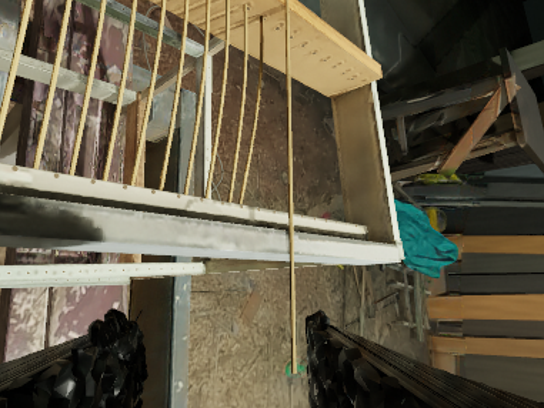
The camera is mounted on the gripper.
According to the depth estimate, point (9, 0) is 0.411 metres from the camera.
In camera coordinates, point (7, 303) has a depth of 0.384 metres.
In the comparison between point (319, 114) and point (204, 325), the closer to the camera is point (204, 325).
